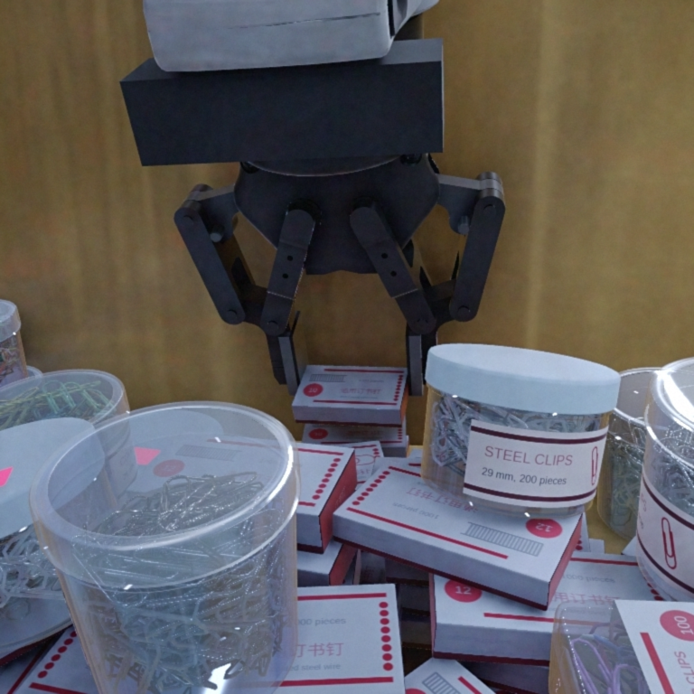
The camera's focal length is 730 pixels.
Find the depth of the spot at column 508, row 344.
0.362 metres
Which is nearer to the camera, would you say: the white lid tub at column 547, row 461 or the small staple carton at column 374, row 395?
the white lid tub
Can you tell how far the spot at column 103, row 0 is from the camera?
0.337 metres
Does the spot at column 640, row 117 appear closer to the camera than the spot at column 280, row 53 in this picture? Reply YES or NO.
NO
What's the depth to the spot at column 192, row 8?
0.183 metres
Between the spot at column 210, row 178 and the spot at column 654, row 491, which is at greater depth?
the spot at column 210, row 178
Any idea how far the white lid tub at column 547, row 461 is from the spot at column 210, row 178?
0.226 metres
